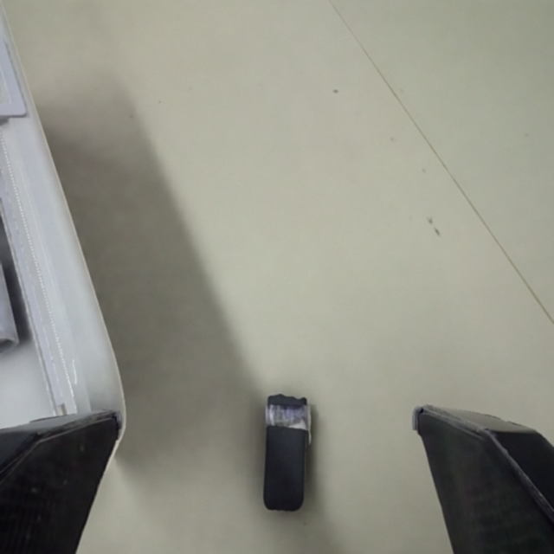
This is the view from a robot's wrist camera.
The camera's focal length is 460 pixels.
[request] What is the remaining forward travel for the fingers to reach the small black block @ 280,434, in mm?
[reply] around 73mm
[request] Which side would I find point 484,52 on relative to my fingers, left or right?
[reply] right
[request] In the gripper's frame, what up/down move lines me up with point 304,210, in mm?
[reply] up: 28mm
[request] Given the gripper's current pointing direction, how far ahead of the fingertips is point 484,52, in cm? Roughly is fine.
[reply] around 20cm
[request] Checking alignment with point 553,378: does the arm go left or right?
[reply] right
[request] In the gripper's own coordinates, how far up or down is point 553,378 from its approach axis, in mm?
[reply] down: 37mm
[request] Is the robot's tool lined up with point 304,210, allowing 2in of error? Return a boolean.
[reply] true
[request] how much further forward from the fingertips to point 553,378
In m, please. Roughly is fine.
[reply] around 0.10m
